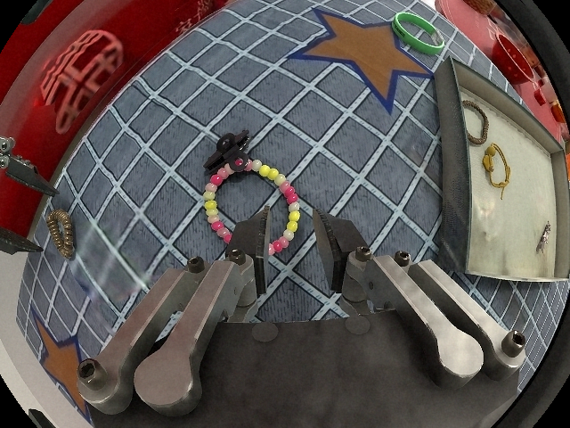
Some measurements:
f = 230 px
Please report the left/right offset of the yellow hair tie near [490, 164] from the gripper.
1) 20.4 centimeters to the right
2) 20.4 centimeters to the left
1) 20.4 centimeters to the right
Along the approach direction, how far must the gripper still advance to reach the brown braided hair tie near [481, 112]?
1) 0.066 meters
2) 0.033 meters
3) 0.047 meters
1) 0.066 meters
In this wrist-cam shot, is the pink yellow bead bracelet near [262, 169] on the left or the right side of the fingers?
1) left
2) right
1) left
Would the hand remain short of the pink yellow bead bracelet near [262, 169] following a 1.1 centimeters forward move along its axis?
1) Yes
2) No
1) Yes
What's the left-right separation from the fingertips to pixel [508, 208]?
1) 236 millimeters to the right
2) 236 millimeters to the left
1) 236 millimeters to the right
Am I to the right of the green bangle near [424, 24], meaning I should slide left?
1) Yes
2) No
2) No
